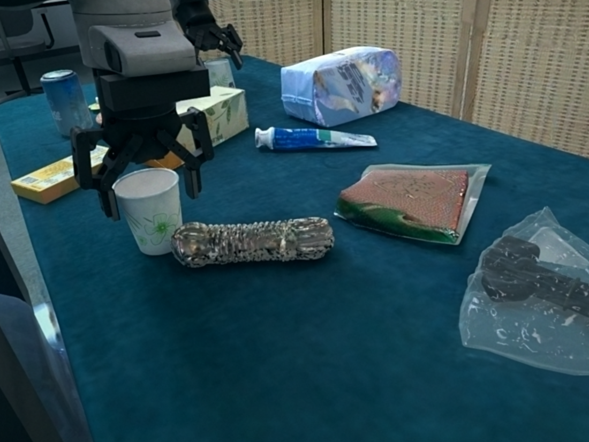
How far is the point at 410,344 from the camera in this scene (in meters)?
0.402

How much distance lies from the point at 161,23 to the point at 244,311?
10.97 inches

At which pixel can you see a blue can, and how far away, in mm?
(72, 100), 872 mm

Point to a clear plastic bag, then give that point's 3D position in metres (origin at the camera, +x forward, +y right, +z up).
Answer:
[567, 305], at (0.391, 0.231, -0.071)

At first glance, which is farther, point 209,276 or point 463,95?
point 463,95

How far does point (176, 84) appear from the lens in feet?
1.365

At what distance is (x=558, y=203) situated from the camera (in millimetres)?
575

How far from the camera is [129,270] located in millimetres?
524

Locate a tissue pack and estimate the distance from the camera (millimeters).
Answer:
(314,98), 811 millimeters

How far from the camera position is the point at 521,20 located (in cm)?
118.6

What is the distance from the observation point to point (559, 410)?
338mm

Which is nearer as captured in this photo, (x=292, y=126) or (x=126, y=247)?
(x=126, y=247)

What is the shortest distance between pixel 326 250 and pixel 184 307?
0.521ft

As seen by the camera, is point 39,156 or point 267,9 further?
point 267,9

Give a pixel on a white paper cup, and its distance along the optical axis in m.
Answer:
(162, 216), 0.517 m

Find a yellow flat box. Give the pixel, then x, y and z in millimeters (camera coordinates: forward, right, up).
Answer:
(60,181), at (685, -342, 57)

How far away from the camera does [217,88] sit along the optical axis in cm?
86.3

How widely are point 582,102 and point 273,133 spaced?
893 millimetres

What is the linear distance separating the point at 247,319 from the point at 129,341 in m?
0.109

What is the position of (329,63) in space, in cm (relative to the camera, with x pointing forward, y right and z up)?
(82.0, 6.2, 27.9)

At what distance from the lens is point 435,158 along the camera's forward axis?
70.9cm

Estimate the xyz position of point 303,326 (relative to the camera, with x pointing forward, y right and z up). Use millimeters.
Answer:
(430, 8, -97)
